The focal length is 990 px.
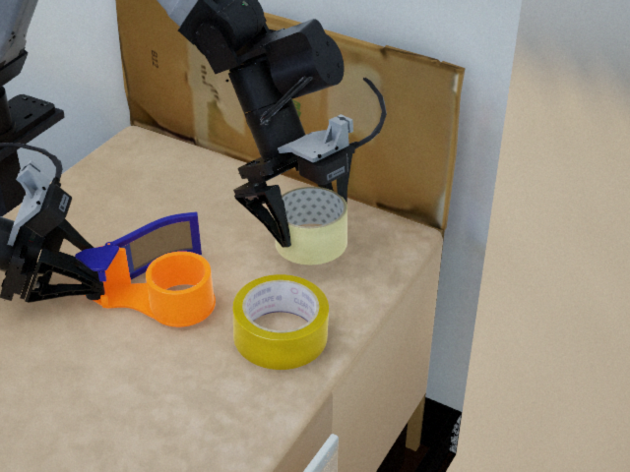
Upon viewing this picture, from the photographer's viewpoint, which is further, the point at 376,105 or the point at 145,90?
the point at 145,90

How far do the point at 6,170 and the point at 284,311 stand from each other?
1.684 feet

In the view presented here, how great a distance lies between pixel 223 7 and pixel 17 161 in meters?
0.494

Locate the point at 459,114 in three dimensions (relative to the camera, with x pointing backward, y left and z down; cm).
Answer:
(-115.8, -16.8, -14.2)

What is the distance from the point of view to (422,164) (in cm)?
121.5

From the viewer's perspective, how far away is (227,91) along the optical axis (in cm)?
131.6

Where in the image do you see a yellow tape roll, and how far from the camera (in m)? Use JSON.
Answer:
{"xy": [249, 307], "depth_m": 1.083}

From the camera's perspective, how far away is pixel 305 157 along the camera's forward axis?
3.448 feet

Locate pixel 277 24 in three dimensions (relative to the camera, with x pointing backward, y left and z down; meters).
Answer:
(-1.214, 0.046, -0.260)

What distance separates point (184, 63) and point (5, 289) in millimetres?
425

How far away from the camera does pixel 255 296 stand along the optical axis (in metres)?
1.086

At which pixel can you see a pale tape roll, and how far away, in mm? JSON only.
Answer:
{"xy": [332, 231], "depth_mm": 1120}

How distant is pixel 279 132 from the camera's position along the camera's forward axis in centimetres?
109.9

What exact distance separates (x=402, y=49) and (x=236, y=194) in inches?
10.06

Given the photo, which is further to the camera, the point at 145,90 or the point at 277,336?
the point at 145,90

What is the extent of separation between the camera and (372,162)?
4.114ft

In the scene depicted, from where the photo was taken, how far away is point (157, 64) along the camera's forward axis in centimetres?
135.7

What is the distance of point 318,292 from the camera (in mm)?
1079

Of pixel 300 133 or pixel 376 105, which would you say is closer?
pixel 300 133
